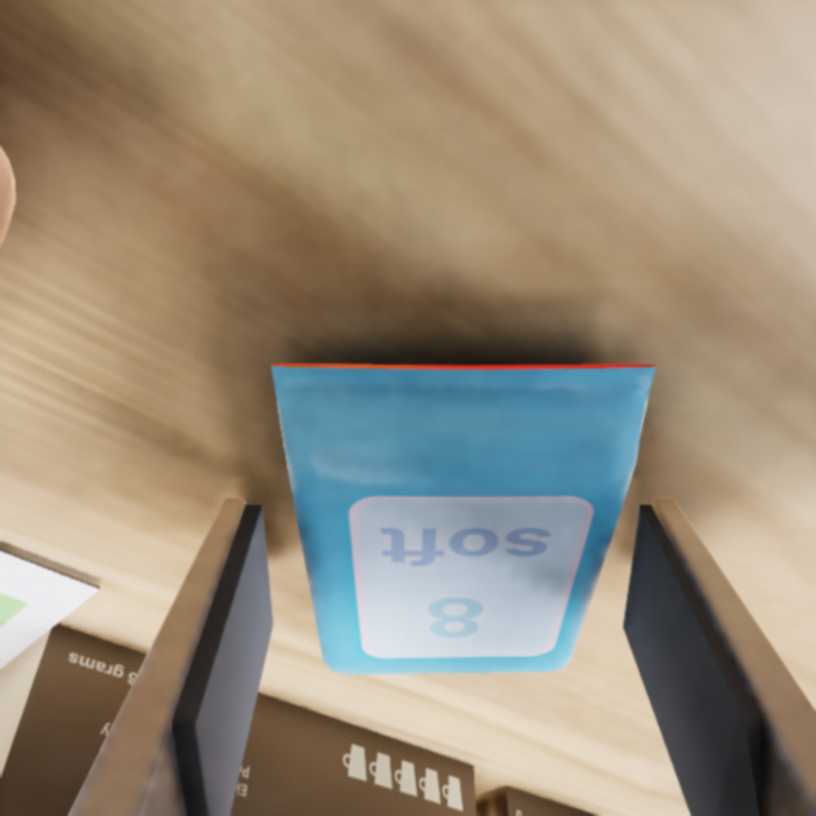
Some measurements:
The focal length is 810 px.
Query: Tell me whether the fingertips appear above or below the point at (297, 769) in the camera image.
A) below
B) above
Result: B
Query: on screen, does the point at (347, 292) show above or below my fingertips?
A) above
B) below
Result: A
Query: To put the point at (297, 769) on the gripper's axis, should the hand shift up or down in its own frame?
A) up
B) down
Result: B
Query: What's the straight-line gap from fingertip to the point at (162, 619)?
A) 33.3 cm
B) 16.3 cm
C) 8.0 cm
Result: C
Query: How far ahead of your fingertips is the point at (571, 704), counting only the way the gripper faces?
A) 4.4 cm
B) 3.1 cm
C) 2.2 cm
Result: A
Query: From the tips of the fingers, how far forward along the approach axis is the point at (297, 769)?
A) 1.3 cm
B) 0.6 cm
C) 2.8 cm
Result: C
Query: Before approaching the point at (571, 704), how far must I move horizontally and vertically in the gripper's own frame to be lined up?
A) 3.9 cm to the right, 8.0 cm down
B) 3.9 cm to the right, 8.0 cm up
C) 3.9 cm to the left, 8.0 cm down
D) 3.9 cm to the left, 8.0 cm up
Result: A
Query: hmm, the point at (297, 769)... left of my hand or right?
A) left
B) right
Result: A
